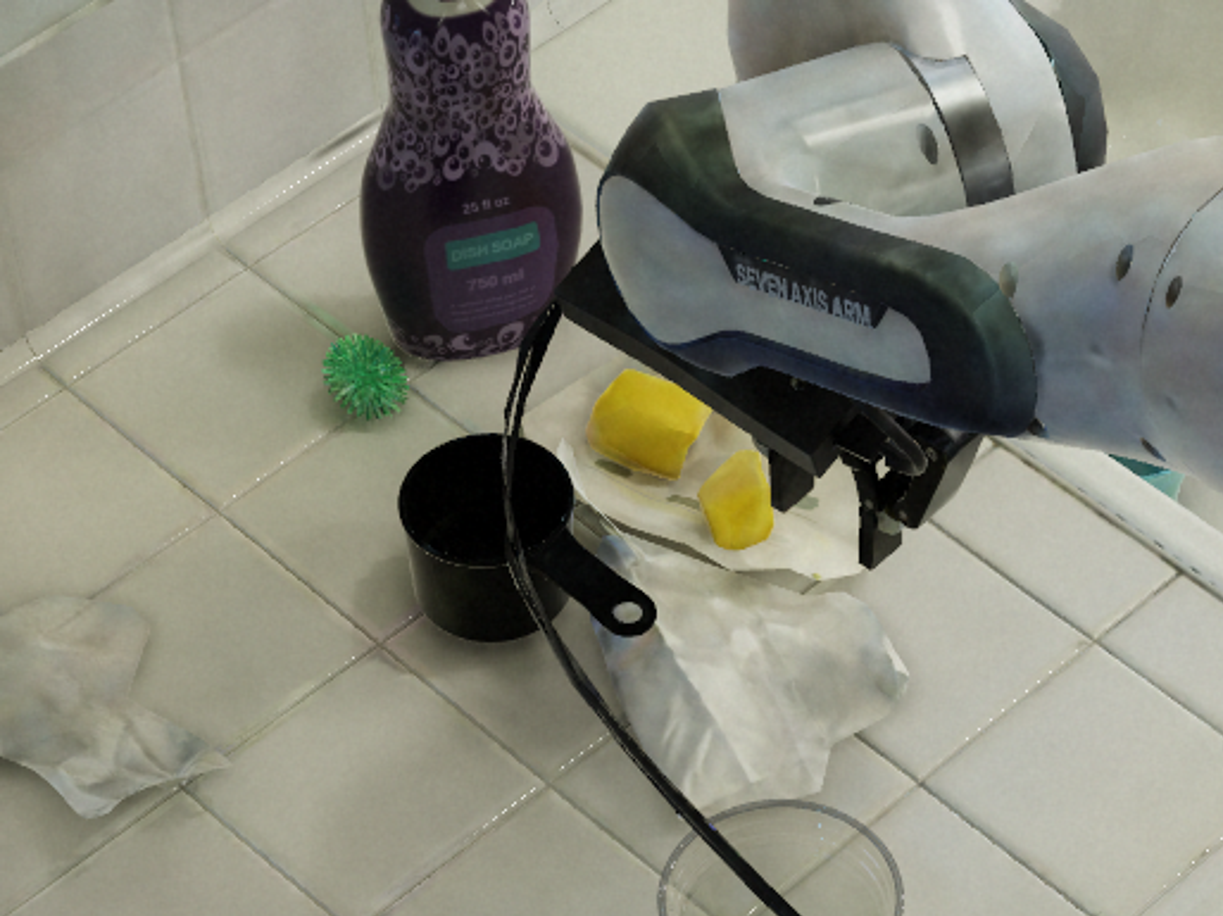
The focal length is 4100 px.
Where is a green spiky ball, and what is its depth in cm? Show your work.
Location: (355, 365)
Edge pixels: (330, 352), (394, 399)
Size in pixels = √((394 − 330)² + (399 − 352)²) = 79 px
True size ≈ 3.6 cm
Distance from the camera = focal length × true size ÷ size in pixels = 4100 × 3.6 ÷ 79 = 186.8 cm
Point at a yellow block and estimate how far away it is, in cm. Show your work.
Location: (741, 512)
Edge pixels: (724, 461), (749, 546)
Size in pixels = √((749 − 724)² + (546 − 461)²) = 89 px
True size ≈ 4.0 cm
Distance from the camera = focal length × true size ÷ size in pixels = 4100 × 4.0 ÷ 89 = 184.3 cm
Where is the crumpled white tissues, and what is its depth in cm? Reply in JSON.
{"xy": [86, 688], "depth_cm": 178.8}
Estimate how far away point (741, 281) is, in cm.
138.0
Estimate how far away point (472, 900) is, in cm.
171.4
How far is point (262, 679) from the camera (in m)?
1.80
